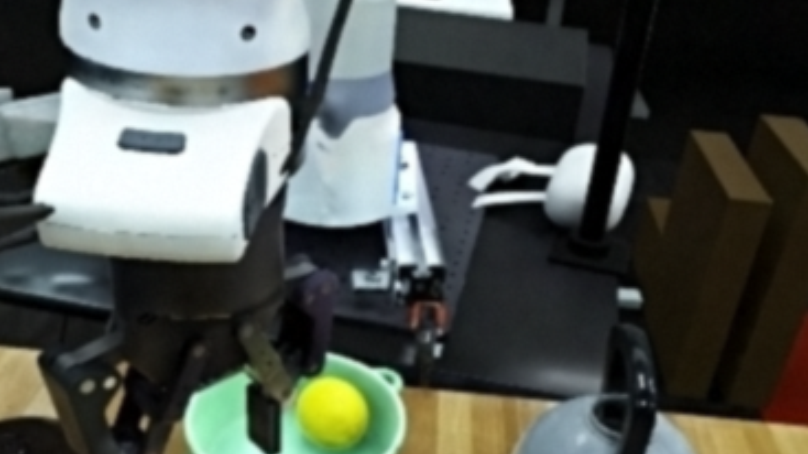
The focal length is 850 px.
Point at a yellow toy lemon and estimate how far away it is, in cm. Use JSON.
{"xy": [346, 413], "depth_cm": 62.2}
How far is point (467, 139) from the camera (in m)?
1.219
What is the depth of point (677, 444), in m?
0.570
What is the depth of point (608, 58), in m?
1.644
